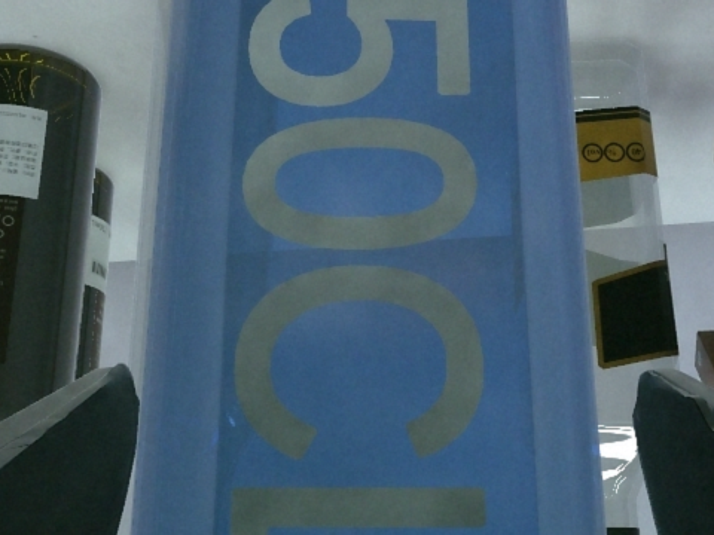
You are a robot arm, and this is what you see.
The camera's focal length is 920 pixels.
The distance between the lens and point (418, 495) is 4.4in.
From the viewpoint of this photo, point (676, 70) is 18.7in away.
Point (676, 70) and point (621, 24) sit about 2.3in from each other.
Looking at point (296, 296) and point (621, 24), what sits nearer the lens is point (296, 296).
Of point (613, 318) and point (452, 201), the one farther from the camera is point (613, 318).
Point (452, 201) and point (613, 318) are 11.6in apart.
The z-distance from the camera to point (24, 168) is 16.9in.
